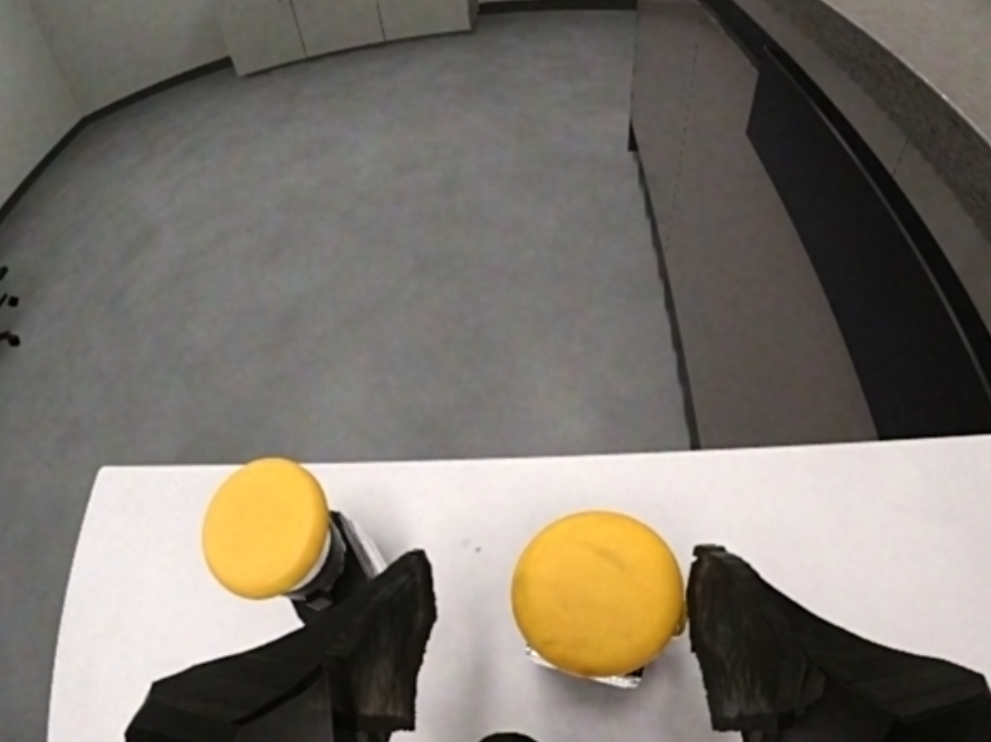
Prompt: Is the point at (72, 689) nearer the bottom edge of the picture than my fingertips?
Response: Yes.

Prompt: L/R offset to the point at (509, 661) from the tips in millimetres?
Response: Probably 20 mm left.

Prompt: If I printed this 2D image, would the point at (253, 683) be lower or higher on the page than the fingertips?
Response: In the 2D image, the point at (253, 683) appears lower than the fingertips.

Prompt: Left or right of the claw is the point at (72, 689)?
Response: The answer is left.

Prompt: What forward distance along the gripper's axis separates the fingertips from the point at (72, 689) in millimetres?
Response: Estimated 10 mm.

